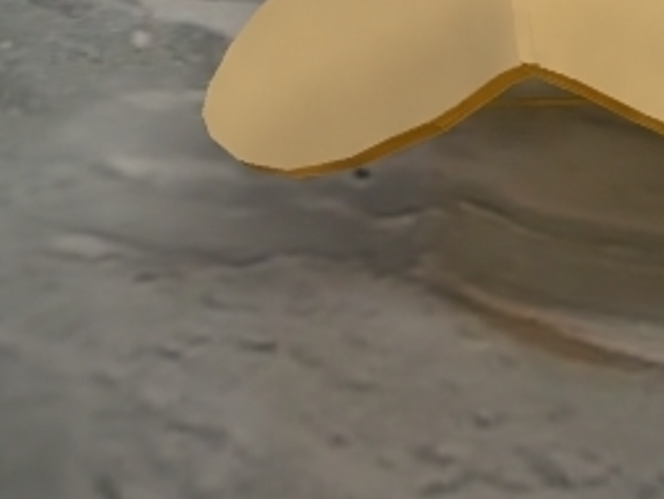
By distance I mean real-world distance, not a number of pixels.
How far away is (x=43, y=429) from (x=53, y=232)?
23mm

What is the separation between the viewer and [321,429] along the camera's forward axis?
11.5 centimetres

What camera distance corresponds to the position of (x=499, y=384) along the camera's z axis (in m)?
0.117

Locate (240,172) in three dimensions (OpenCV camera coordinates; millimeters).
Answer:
(-9, -8, 135)

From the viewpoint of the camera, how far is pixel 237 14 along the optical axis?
0.498 ft

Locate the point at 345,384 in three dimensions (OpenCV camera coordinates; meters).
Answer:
(0.001, 0.012, 0.118)

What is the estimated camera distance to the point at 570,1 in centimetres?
8.5

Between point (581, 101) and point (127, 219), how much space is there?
4.8 cm

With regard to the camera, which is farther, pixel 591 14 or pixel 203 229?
pixel 203 229

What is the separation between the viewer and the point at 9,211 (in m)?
0.133

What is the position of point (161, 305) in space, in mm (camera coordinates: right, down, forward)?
(-16, 5, 125)

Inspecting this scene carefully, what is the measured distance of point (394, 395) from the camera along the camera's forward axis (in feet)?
0.383

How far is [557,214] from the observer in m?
0.130

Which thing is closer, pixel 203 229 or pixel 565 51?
pixel 565 51

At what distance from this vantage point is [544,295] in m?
0.123

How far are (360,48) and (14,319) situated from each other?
0.047m

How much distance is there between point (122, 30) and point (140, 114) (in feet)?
0.047

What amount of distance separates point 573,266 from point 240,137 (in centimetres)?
3.7

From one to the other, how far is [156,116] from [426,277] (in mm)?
36

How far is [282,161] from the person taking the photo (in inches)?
3.81
